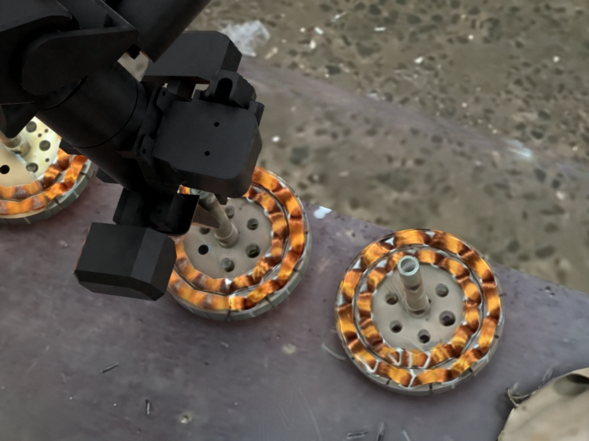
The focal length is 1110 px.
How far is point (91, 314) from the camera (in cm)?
85.5
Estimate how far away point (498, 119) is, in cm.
222.7
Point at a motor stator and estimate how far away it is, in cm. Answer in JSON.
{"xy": [365, 293], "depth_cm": 82.4}
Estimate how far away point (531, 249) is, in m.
2.039
